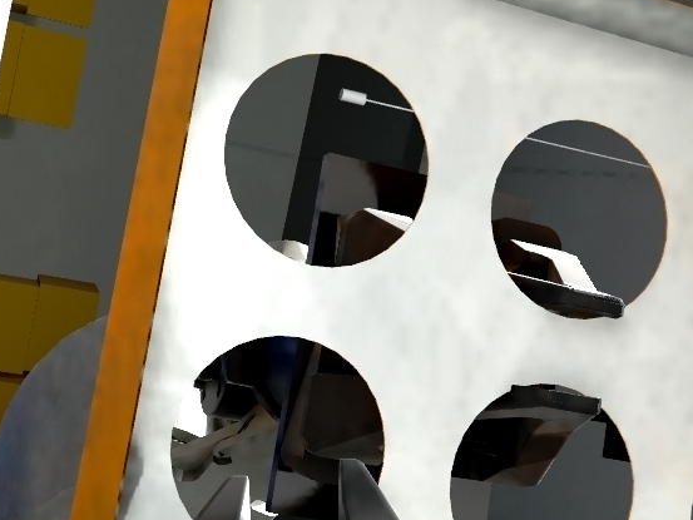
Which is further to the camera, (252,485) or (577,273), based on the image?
(252,485)

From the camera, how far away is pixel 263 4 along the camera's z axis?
22.2cm

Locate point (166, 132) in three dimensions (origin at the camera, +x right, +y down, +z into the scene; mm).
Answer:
(-33, -23, 204)

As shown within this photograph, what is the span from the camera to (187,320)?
213mm

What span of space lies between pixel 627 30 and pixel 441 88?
45 millimetres

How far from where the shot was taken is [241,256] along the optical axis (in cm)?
21.7

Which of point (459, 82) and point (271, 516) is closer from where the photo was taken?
point (459, 82)

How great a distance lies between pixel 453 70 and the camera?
235 mm

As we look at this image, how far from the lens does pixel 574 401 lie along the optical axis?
0.755 ft

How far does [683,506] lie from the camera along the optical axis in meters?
0.25

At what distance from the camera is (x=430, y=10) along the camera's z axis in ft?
0.77

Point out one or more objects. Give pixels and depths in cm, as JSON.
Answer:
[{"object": "white holed insert", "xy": [681, 385], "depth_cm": 24.8}]

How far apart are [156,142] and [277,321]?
0.04 meters

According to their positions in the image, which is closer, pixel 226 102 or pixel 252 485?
pixel 226 102

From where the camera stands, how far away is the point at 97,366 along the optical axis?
46.5 cm

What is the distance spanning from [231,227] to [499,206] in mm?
137

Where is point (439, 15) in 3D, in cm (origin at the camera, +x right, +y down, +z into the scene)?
(1.9, -5.1, 23.5)

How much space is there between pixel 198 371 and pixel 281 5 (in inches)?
2.93
